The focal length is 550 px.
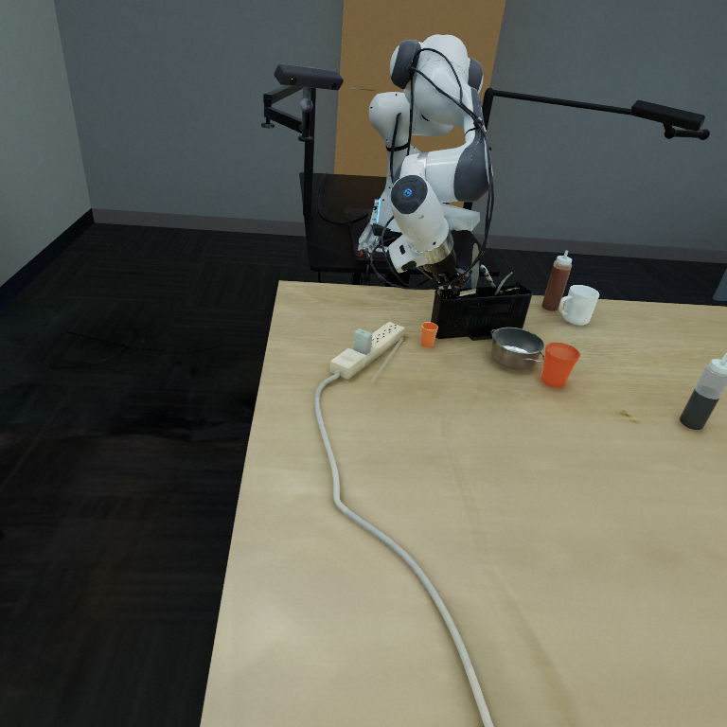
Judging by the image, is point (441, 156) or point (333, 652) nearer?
point (333, 652)

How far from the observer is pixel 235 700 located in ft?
2.088

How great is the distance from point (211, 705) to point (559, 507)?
2.013ft

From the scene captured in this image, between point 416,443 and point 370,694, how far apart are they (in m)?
0.471

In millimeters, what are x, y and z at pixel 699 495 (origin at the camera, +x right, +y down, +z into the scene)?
(606, 238, 999)

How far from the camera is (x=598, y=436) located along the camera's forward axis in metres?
1.118

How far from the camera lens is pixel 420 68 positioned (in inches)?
45.29

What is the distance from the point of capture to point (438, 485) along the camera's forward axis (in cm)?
96.3

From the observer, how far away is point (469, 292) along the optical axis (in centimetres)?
135.0

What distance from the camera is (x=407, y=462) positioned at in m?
1.005

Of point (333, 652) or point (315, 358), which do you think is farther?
point (315, 358)

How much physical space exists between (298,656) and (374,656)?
0.095 metres

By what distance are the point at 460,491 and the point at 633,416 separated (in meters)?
0.489

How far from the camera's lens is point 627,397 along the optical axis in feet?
4.102

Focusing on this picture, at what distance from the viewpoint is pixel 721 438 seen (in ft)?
3.771

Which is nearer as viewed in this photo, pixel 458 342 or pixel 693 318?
pixel 458 342

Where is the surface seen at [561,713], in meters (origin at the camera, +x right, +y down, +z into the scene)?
(0.236, 0.417, 0.659)
